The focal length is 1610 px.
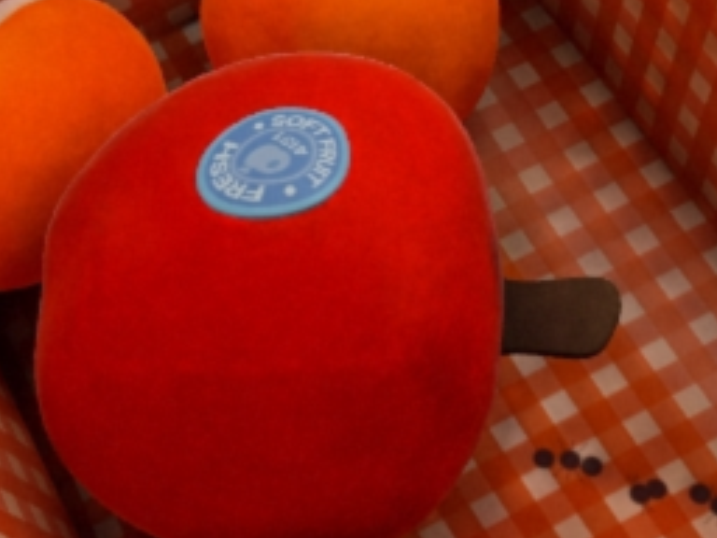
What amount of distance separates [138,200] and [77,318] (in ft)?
0.06

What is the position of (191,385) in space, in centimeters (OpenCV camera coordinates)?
(-2.3, 1.6, 22.3)

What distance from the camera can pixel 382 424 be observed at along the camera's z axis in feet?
0.74

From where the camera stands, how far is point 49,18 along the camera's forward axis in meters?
0.27

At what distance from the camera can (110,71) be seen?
0.27 metres

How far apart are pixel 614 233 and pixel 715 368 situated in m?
0.03

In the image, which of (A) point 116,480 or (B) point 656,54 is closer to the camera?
(A) point 116,480

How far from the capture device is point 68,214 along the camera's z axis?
0.813ft

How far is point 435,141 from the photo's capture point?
0.24 m

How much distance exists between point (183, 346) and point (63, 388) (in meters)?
0.02

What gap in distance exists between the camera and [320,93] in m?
0.24

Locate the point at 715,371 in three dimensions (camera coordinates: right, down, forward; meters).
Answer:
(0.064, 0.018, 0.291)

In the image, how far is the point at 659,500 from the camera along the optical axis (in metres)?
0.28

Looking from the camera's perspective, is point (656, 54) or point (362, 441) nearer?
point (362, 441)

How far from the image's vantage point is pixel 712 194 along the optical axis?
0.30 metres

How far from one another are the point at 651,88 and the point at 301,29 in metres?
0.07

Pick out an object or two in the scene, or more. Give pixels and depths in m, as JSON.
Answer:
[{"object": "large red toy apple", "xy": [273, 242], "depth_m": 0.224}]
